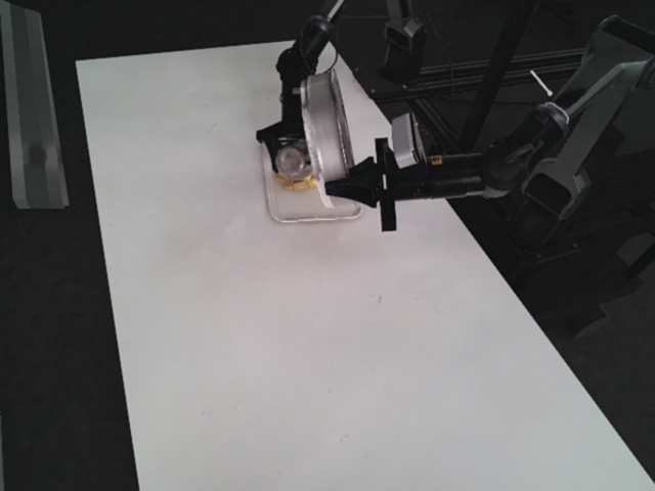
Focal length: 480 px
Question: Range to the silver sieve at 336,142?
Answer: 63.4 cm

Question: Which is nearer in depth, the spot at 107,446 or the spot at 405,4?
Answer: the spot at 405,4

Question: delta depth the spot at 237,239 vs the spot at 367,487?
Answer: 25.2 cm

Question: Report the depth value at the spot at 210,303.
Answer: 82.6 cm

